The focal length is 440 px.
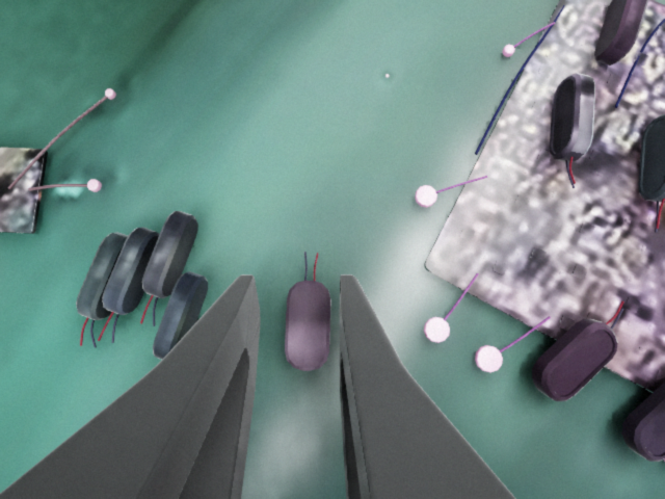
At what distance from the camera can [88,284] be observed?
10.1cm

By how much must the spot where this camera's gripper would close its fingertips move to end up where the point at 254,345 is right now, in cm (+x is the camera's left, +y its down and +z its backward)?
(0.9, 1.0, 0.5)

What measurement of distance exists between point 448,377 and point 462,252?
3.1 cm

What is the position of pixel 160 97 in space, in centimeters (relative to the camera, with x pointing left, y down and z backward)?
(4.7, -4.2, -12.0)

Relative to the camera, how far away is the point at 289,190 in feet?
0.38

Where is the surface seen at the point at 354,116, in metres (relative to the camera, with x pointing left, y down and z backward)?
(-0.006, -0.036, -0.119)

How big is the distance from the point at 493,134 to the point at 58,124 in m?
0.12

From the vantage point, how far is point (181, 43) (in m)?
0.12

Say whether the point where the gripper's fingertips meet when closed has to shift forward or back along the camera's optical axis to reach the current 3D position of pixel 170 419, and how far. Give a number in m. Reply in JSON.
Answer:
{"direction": "back", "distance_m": 0.045}

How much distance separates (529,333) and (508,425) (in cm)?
2.3

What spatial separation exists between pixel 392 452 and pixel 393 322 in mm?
65

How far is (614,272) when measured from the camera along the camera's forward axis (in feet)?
0.36

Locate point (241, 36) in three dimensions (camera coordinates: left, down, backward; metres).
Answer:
(0.025, -0.060, -0.123)

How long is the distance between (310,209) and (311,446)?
59 mm

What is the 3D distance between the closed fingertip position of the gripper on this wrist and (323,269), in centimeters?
1.8

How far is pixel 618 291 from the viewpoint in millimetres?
108

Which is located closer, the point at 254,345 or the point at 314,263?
the point at 254,345

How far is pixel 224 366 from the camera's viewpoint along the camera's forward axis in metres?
0.07

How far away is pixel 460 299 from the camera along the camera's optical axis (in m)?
0.11

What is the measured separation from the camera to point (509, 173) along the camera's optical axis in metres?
0.11

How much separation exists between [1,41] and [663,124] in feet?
0.58

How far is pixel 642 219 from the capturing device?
0.11 metres

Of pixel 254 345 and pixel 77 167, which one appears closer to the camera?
pixel 254 345

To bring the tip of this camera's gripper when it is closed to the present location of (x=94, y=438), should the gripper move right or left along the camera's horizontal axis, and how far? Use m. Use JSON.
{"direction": "left", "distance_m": 0.019}
